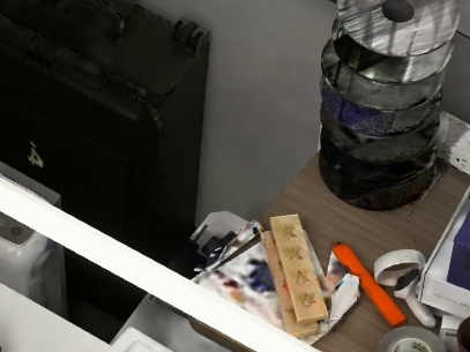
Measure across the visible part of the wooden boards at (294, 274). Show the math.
True size ≈ 7.5 cm
Endpoints: (272, 281), (315, 269)
Size in the image = √((315 - 272)² + (281 - 269)²) = 45 px
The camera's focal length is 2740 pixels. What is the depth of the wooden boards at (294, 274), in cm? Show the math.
Depth = focal length × true size / size in the image = 2740 × 7.5 / 45 = 456.7 cm
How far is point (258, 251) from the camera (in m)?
4.602
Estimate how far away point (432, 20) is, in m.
4.422
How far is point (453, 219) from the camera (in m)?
4.507
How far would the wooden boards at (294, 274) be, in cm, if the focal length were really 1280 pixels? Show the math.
Depth = focal length × true size / size in the image = 1280 × 7.5 / 45 = 213.3 cm
